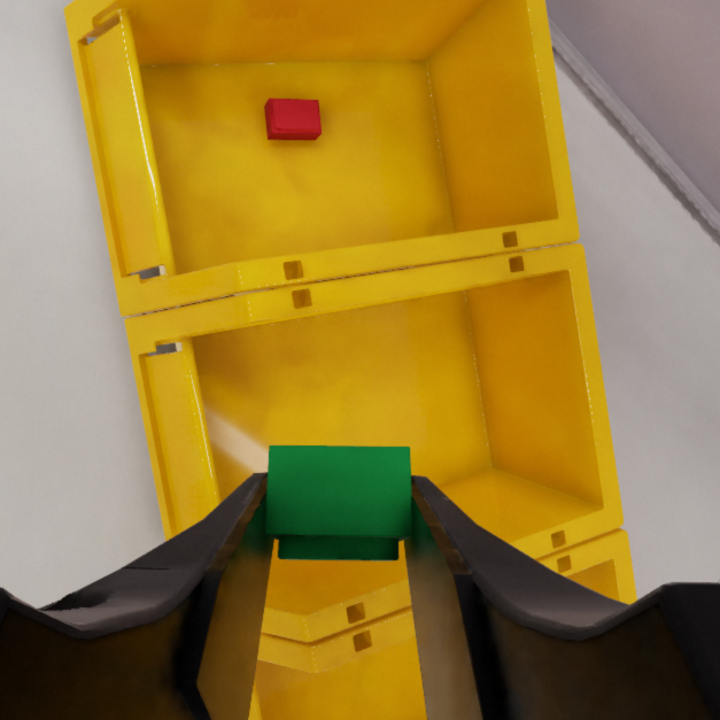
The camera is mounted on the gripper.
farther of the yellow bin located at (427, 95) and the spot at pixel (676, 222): spot at pixel (676, 222)
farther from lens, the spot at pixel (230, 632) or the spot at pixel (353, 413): spot at pixel (353, 413)
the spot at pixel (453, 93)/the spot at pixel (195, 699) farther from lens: spot at pixel (453, 93)
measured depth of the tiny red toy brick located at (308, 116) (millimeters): 262
